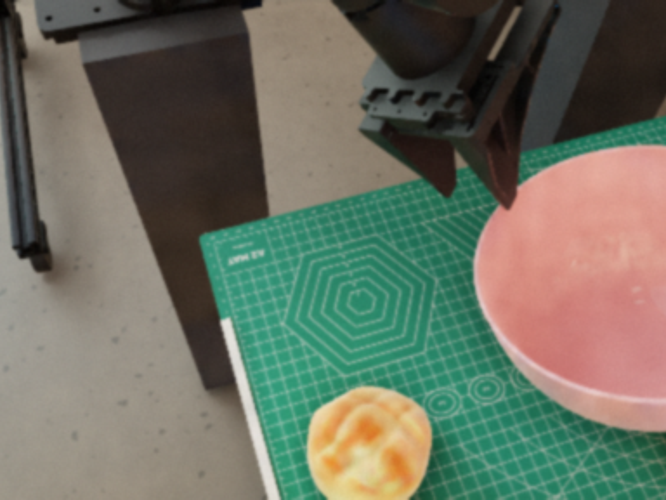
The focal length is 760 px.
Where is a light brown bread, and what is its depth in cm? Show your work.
Pixel: (387, 440)
Edges: (307, 443), (431, 443)
Apparent size = 431 − 307 = 124 px
Actual size ≈ 7.6 cm
Depth = focal length × actual size / apparent size = 760 × 7.6 / 124 = 46.6 cm
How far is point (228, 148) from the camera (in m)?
0.771
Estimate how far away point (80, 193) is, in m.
1.477
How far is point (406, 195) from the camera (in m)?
0.605
